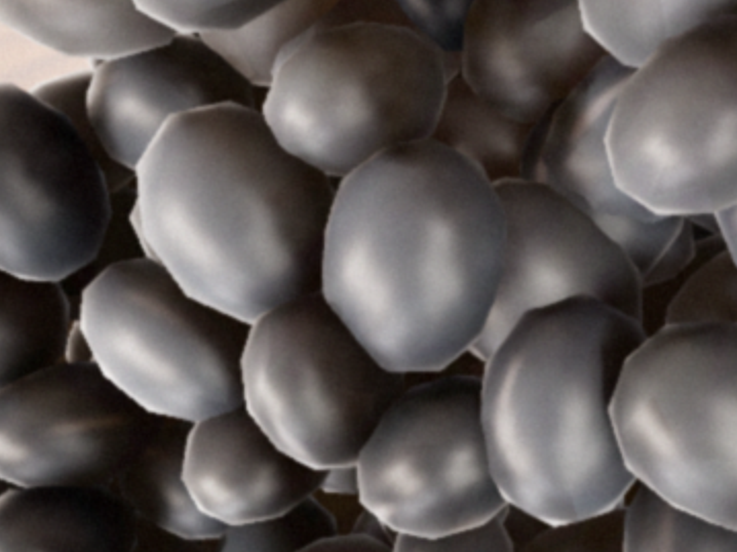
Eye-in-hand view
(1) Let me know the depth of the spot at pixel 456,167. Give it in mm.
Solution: 63 millimetres.
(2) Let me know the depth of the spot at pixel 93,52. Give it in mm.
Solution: 69 millimetres.
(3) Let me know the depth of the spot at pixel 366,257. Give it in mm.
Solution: 63 millimetres.
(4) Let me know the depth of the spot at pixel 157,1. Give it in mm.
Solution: 64 millimetres.
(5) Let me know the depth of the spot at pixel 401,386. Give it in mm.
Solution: 68 millimetres.
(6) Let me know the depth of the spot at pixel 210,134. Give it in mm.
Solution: 64 millimetres.
